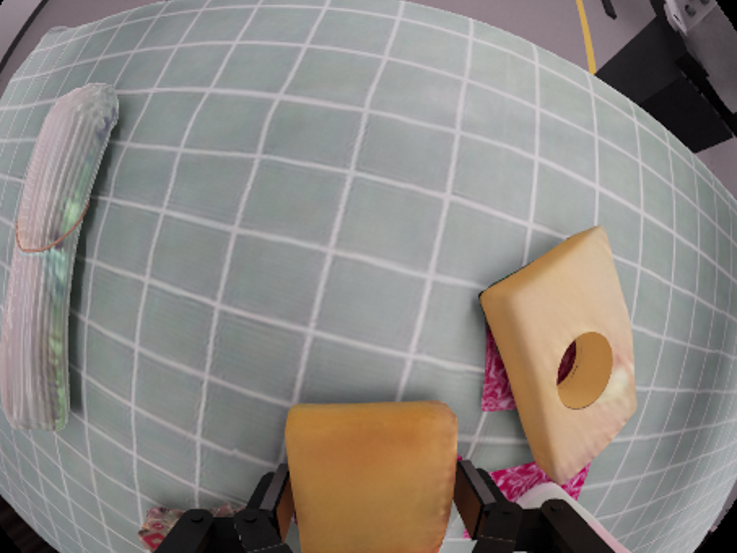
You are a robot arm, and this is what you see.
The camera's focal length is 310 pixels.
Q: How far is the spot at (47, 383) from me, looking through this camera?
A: About 9.8 cm
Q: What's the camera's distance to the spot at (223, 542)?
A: About 6.8 cm
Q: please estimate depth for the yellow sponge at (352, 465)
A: About 10.4 cm
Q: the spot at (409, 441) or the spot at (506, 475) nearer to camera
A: The spot at (409, 441)
